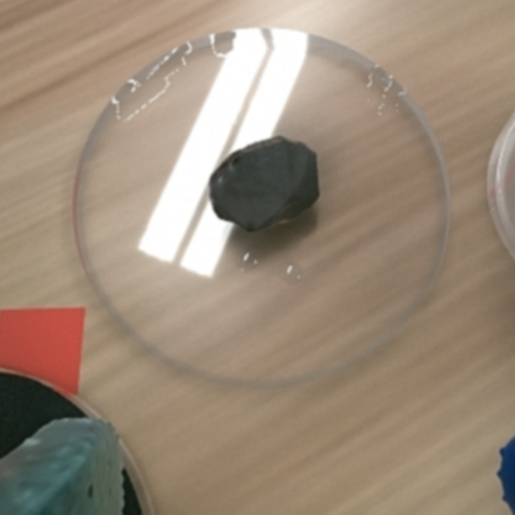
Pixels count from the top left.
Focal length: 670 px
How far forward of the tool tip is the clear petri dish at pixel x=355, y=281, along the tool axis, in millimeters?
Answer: 67 mm
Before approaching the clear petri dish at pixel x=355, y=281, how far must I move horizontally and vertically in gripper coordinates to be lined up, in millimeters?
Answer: right 14 mm, down 27 mm
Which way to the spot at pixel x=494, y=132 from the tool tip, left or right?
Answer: right
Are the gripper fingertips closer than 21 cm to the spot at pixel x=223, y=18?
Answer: yep
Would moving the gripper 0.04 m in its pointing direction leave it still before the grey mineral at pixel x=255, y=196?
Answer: yep
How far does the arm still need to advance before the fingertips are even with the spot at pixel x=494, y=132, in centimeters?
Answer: 9.8 cm
